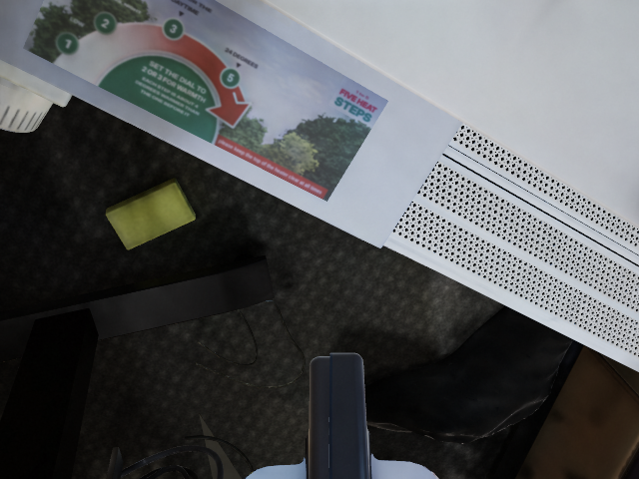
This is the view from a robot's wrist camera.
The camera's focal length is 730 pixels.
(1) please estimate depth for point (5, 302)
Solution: Approx. 113.2 centimeters.
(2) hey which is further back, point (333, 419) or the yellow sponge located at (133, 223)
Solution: The yellow sponge located at (133, 223).
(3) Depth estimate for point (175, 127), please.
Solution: Approx. 44.4 centimeters.
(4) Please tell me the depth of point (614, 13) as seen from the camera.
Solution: Approx. 28.2 centimeters.
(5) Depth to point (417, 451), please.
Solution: Approx. 140.5 centimeters.
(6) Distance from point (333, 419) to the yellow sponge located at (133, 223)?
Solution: Approx. 99.7 centimeters.
